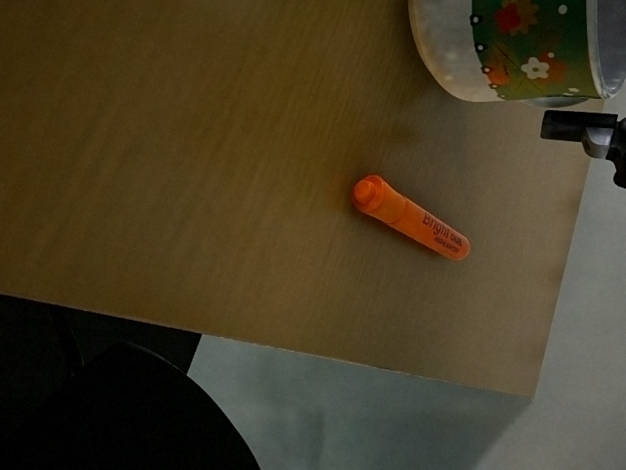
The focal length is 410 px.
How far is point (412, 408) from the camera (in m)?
0.642
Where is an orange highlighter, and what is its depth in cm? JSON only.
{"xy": [451, 243], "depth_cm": 26.2}
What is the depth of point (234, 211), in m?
0.160
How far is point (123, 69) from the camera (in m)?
0.124
